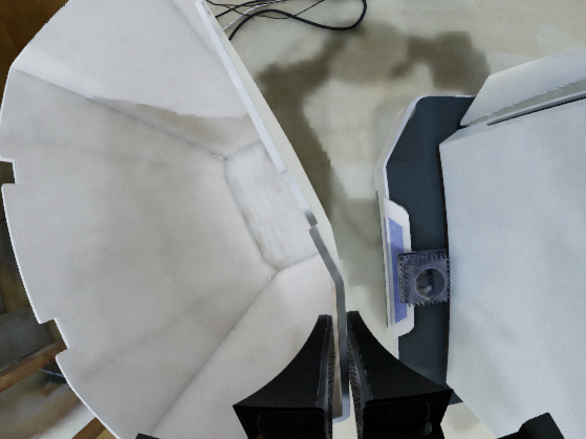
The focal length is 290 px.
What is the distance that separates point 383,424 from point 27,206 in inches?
9.57

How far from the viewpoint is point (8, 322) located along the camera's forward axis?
557 millimetres

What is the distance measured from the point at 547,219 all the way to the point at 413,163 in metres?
0.233

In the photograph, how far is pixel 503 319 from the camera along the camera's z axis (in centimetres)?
22.3

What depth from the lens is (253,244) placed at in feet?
1.846

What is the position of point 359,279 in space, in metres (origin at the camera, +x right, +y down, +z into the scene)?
(0.132, 0.120, 0.565)

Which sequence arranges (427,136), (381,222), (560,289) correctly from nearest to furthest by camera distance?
(560,289)
(427,136)
(381,222)

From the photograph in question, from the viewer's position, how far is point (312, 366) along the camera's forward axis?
0.088m

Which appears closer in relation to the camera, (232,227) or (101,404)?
(101,404)

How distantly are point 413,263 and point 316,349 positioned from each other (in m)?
0.283

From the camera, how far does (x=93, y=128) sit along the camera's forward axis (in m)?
0.242

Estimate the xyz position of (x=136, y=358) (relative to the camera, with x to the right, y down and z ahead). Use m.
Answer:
(-0.124, 0.105, 0.186)

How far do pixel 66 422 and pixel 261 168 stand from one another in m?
0.753

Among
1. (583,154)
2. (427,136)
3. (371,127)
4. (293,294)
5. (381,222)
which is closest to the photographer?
(583,154)

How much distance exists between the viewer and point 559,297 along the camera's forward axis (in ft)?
0.484

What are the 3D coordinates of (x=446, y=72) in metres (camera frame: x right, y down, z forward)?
(0.326, -0.329, 0.520)

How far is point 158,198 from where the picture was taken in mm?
328

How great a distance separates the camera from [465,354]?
298 millimetres

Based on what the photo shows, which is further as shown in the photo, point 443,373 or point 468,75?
point 468,75

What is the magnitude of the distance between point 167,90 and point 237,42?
38.5cm

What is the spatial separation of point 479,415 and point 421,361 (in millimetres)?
147

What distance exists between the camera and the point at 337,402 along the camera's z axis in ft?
0.357

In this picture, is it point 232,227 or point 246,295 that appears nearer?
point 246,295
